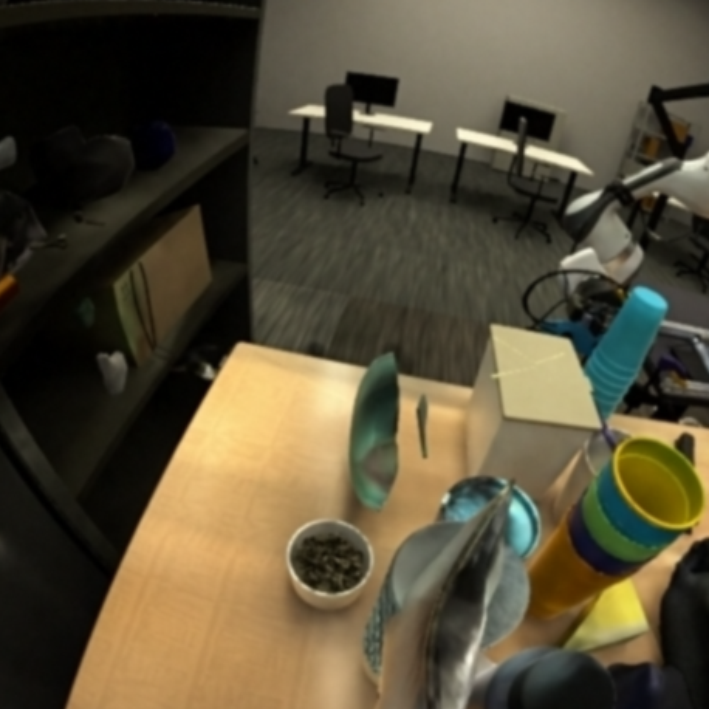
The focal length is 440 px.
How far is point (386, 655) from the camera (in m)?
0.182
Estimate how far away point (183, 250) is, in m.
0.982
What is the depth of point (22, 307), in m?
0.462
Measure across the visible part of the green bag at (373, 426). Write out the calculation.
Real size ≈ 16.1 cm
Edges: (371, 509), (375, 360)
Apparent size = sqrt((375 - 371)^2 + (509 - 360)^2) = 149 px
